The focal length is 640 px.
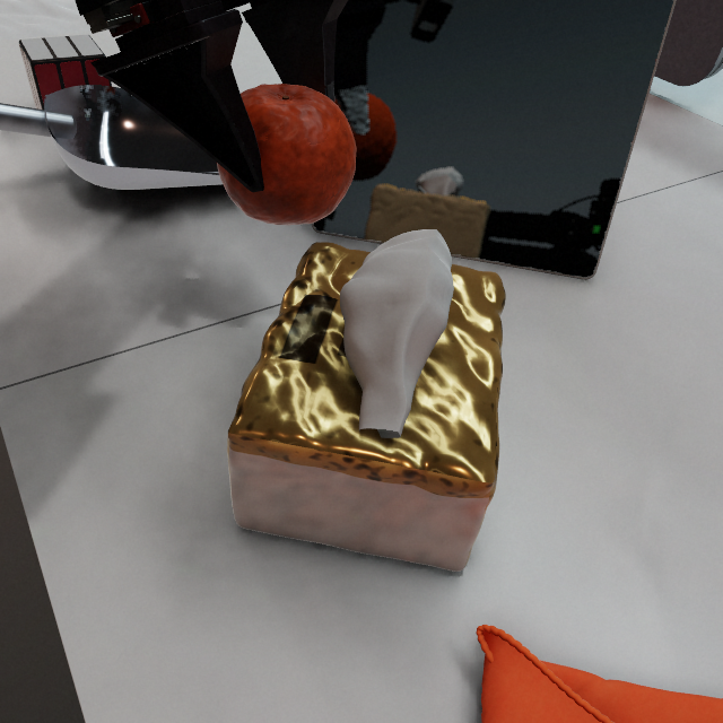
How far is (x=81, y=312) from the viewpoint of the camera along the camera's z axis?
0.36 meters

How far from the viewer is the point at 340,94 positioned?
1.321ft

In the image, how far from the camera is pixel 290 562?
257mm

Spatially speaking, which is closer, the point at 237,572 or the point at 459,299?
the point at 237,572

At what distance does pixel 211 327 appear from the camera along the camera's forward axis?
0.36 meters

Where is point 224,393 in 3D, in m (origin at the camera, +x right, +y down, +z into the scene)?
(-0.069, 0.016, 0.322)

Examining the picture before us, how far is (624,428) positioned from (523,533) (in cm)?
9.1

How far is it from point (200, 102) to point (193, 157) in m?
0.23

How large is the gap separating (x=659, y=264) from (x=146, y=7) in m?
0.36

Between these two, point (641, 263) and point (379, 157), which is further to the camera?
point (641, 263)

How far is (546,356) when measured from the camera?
1.191ft

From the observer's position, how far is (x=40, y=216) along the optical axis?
16.87 inches

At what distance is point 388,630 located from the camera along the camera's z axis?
23.9 centimetres

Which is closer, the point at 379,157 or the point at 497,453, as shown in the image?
the point at 497,453

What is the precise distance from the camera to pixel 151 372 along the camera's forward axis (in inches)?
12.95

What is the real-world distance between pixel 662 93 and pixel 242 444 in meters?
0.70

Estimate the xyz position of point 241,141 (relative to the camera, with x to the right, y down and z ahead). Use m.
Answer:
(-0.053, -0.096, 0.280)

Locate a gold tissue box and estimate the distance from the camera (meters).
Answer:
[395, 430], 0.219 meters
